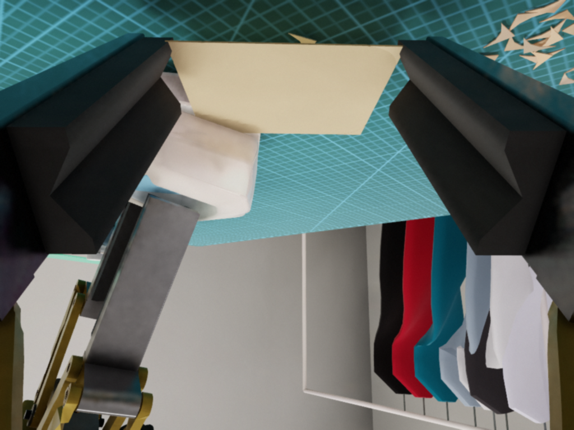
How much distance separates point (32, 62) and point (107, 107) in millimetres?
96

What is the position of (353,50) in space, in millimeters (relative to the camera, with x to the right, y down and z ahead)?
(17, -41, 114)

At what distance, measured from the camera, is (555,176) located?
2.43 inches

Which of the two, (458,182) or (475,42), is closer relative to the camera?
(458,182)

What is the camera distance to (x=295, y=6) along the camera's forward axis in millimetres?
120

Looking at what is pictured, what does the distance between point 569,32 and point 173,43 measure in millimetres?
110

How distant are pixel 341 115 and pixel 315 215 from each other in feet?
0.709

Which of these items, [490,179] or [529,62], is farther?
[529,62]

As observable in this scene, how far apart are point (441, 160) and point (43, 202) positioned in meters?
0.069

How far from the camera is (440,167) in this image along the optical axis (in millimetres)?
88

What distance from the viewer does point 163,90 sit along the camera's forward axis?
0.119m

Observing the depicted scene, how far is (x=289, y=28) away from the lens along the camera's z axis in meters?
0.129

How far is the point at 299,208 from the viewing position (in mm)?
340

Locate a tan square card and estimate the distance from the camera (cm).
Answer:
[252,70], 12.4 cm

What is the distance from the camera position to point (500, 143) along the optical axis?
0.062 m

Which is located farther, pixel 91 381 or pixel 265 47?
pixel 91 381

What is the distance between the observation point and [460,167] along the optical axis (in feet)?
0.268

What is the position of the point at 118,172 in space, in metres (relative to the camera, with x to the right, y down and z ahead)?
(-0.030, -0.008, 0.082)
